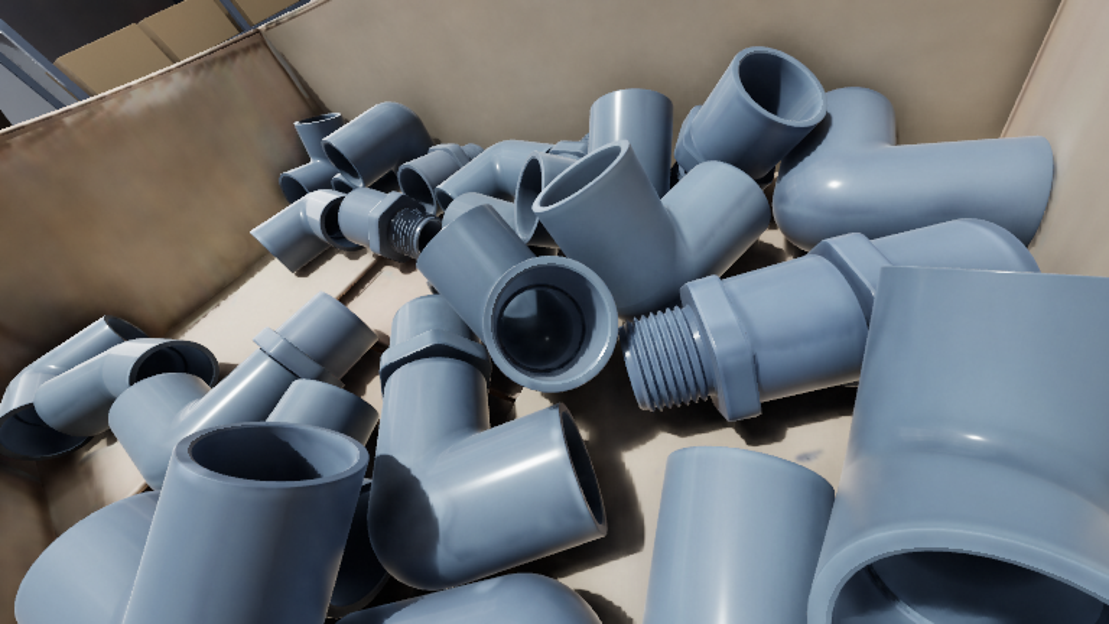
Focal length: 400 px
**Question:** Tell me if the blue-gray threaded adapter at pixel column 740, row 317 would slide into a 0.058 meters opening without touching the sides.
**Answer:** yes

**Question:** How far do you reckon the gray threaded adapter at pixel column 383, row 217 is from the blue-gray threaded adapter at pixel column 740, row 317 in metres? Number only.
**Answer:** 0.145

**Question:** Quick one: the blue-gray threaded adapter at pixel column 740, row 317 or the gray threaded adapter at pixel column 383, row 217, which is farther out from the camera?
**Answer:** gray threaded adapter

